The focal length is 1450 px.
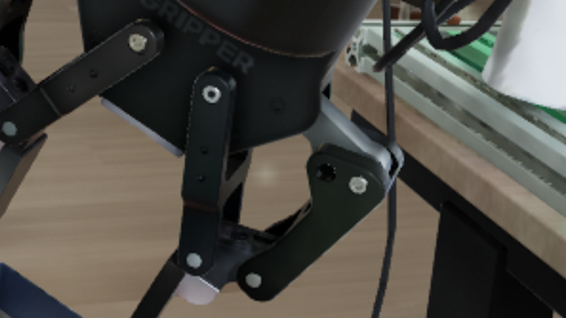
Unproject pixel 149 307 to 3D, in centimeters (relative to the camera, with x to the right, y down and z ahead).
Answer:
(-4.2, 4.7, 45.7)

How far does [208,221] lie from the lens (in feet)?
1.43

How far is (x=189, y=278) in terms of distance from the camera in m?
0.45

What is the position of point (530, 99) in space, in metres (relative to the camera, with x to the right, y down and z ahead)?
(0.170, -0.040, 1.010)

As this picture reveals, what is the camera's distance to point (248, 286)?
44.1 centimetres

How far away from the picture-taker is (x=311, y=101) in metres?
0.41

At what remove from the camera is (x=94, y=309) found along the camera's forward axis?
240.2cm

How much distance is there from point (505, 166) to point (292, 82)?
0.61 meters

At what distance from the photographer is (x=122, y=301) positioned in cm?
244.1

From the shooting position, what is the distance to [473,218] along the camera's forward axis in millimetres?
1077

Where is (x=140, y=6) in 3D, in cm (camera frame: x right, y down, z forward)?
(-4.1, -4.4, 41.8)

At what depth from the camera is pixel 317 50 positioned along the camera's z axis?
1.309 ft

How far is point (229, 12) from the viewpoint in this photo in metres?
0.38
